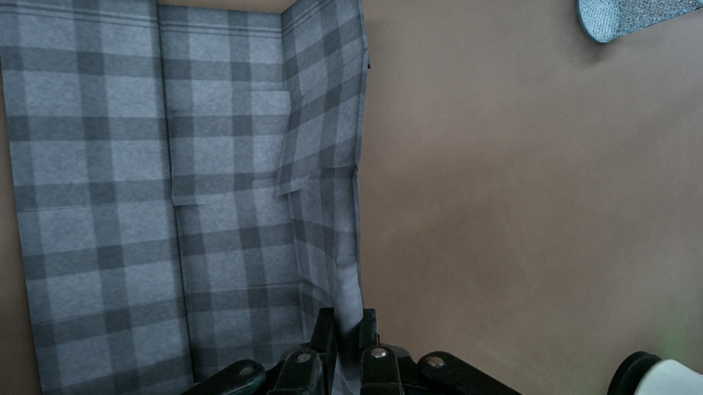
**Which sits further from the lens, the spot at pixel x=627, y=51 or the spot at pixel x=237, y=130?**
The spot at pixel x=627, y=51 is the farther one.

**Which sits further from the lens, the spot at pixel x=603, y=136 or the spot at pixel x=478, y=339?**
The spot at pixel x=603, y=136 is the farther one.

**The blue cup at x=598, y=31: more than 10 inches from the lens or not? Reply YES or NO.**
YES

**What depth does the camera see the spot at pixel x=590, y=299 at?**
I'd estimate 16.1 inches.

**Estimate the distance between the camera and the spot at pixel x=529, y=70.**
Somewhere near 14.3 inches.

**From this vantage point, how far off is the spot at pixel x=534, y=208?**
It's roughly 14.5 inches from the lens.

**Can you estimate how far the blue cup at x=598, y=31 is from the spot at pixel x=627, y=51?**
Somewhere around 2.7 inches.

